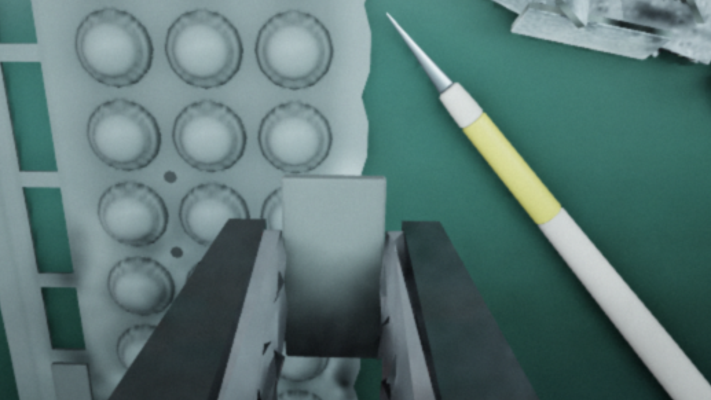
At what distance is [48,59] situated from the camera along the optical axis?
0.489ft

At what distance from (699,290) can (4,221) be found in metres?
0.206

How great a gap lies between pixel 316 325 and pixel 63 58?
0.119 metres

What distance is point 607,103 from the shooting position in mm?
159

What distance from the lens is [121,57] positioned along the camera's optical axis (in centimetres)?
14.4

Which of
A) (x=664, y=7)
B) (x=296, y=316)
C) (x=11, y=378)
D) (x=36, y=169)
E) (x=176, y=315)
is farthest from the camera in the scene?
(x=11, y=378)

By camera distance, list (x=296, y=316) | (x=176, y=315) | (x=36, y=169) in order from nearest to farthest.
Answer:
1. (x=176, y=315)
2. (x=296, y=316)
3. (x=36, y=169)

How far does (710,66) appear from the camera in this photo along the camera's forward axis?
0.511 feet

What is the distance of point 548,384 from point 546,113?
0.089m

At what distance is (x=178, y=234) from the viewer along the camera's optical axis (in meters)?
0.168

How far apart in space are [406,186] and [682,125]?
0.249 feet

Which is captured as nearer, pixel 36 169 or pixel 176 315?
pixel 176 315

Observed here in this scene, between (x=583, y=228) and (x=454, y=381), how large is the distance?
0.143m

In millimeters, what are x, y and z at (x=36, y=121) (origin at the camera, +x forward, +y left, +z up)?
(157, 87, 21)

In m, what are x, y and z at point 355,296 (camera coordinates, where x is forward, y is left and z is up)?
(0.068, 0.000, -0.011)

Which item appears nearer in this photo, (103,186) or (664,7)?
(664,7)

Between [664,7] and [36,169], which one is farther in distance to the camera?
[36,169]

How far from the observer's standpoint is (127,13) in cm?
14.5

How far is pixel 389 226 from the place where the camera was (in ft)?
0.559

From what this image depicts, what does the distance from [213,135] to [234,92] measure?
13 mm

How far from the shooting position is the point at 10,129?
0.510ft

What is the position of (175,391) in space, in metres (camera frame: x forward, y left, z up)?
(0.040, 0.012, -0.013)

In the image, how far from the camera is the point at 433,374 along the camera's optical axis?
0.144ft
